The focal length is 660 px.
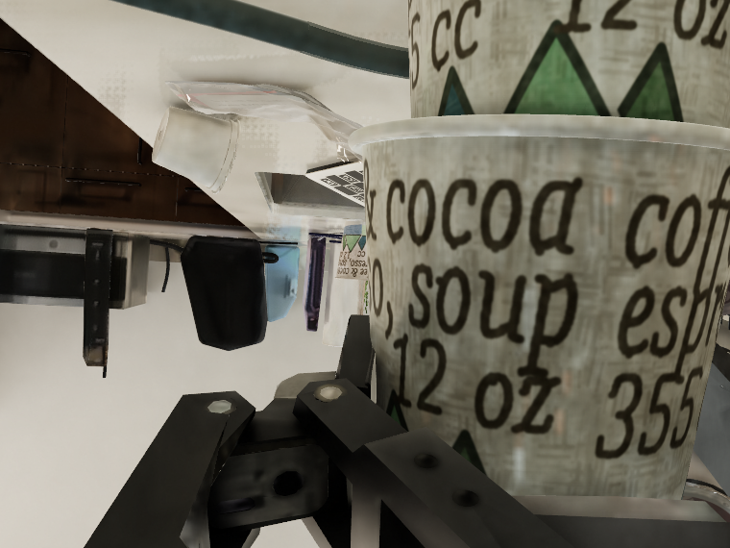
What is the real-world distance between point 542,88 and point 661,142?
0.079 ft

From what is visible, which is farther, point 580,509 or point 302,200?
point 302,200

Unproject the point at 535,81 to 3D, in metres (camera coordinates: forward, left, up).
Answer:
(0.119, -0.031, 0.035)

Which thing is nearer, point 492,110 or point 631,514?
point 631,514

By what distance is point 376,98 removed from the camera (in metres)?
0.377

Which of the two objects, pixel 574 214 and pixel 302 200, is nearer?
pixel 574 214

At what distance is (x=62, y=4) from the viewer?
267 mm

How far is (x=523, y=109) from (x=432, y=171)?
0.069 ft

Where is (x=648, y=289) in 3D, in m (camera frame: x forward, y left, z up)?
(0.110, -0.048, -0.003)

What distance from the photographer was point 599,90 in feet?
0.381

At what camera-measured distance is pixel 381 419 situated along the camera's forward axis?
0.362ft

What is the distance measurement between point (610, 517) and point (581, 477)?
22 mm

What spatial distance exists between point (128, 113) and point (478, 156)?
0.404 metres

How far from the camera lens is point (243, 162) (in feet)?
2.115

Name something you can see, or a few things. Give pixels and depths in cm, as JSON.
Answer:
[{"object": "white cup", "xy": [189, 136], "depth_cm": 41.9}]

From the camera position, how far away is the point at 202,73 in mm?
350

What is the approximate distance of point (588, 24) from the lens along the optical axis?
0.116 metres

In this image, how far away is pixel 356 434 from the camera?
10.6cm
